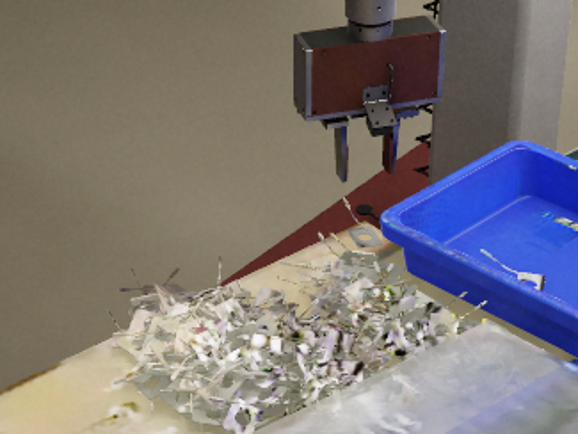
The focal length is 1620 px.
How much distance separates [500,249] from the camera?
70.50 inches

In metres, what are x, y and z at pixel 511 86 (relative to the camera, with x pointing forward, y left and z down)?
(2.233, -0.303, -0.179)

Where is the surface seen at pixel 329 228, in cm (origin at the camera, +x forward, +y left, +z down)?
(258.8, -6.5, 1.8)

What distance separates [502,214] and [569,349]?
0.271 meters

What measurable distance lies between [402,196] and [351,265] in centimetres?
93.6

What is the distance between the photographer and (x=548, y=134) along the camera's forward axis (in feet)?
7.720

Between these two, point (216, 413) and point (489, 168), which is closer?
point (216, 413)

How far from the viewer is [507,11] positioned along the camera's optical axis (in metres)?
2.184

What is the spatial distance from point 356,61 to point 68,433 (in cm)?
48.3

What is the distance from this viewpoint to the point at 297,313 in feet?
5.534

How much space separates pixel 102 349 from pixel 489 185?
19.59 inches

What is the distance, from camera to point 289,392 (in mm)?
1522

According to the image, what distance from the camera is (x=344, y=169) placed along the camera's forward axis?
1.748 m

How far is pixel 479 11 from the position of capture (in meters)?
2.212

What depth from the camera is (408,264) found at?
1.742 m

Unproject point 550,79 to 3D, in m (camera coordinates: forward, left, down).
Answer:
(2.296, -0.366, -0.194)

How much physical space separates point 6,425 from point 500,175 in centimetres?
65.5

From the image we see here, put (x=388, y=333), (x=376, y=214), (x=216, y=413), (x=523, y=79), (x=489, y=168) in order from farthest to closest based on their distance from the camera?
(x=376, y=214)
(x=523, y=79)
(x=489, y=168)
(x=388, y=333)
(x=216, y=413)

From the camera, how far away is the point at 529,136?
7.548 ft

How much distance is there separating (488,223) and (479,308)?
0.168m

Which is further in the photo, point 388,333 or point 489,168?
point 489,168

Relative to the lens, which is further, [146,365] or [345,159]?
[345,159]

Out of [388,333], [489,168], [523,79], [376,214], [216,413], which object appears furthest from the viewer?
[376,214]
